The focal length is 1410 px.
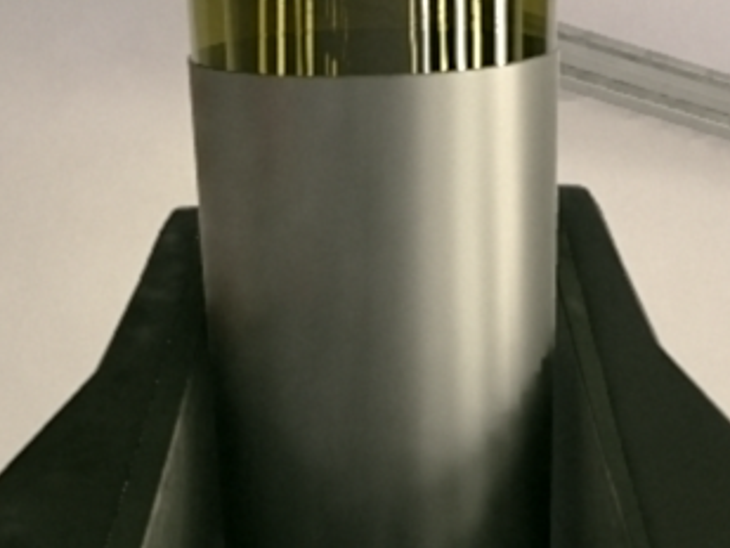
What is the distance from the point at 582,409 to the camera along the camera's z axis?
0.11 meters

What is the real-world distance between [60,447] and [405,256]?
29 mm

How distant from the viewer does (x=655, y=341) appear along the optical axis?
112 millimetres

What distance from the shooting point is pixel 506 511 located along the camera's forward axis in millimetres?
110

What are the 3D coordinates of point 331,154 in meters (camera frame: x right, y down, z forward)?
(-0.002, -0.008, 0.099)

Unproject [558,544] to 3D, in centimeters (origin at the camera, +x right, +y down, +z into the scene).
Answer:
(1.7, 2.3, 12.3)

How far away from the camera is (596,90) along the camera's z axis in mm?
879

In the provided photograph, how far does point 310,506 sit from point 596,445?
22 millimetres

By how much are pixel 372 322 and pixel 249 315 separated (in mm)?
10

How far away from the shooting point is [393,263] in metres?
0.10

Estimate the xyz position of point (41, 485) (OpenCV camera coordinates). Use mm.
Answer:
(-23, 15, 101)

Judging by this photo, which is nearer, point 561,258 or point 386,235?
point 386,235

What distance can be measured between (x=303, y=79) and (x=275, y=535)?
36 mm

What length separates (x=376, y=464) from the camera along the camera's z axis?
0.10 m

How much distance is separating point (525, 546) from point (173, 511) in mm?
28

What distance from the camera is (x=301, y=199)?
0.10 meters

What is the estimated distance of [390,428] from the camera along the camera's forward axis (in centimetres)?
10.5

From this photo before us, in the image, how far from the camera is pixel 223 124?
4.05 inches
